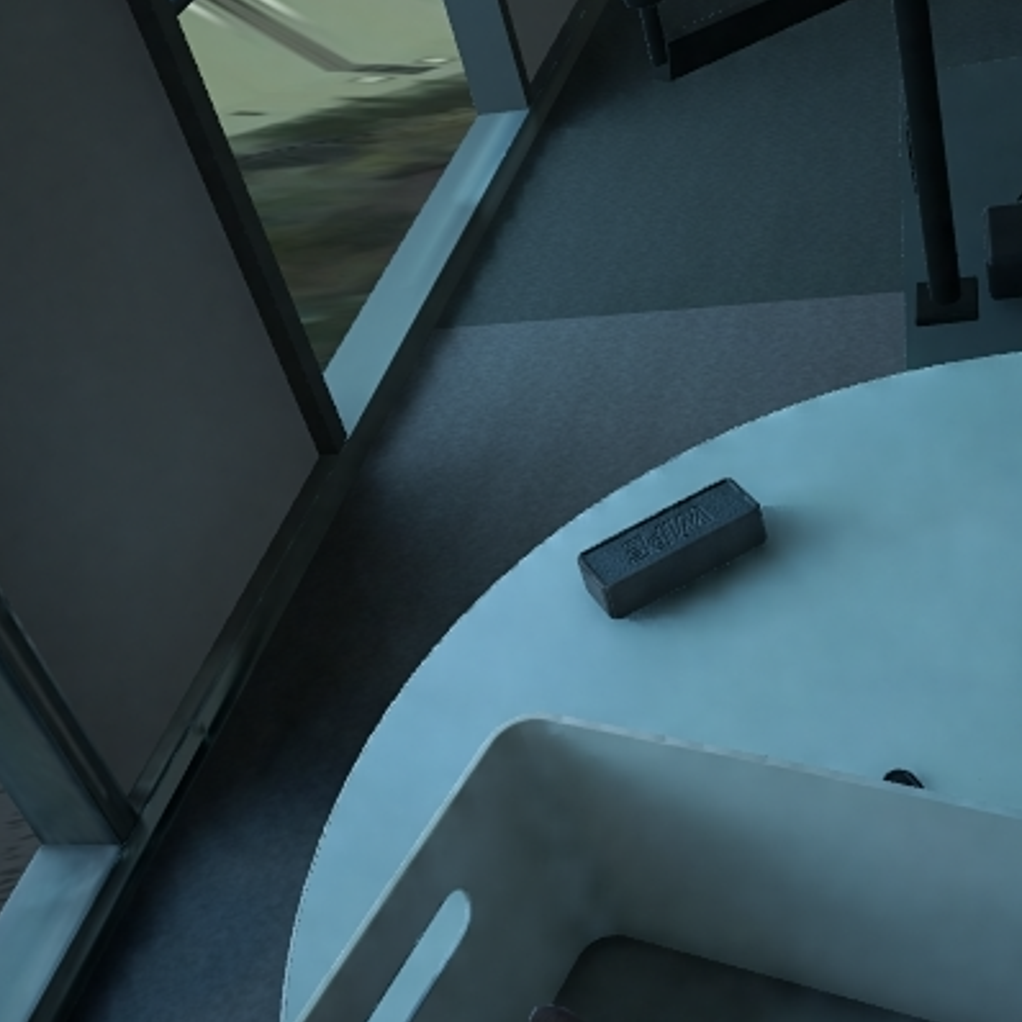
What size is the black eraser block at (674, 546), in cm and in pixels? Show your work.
True span ~ 13.0 cm
Endpoints: (588, 592), (756, 503)
Span in pixels = sqrt((756 - 588)**2 + (592 - 503)**2) = 190 px
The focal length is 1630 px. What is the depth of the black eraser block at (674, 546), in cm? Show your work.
Depth = focal length * true span / span in pixels = 1630 * 13.0 / 190 = 111.5 cm
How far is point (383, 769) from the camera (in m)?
1.038
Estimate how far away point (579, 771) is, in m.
0.820
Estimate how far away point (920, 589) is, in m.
1.060
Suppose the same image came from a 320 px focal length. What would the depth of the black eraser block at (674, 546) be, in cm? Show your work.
Depth = focal length * true span / span in pixels = 320 * 13.0 / 190 = 21.9 cm
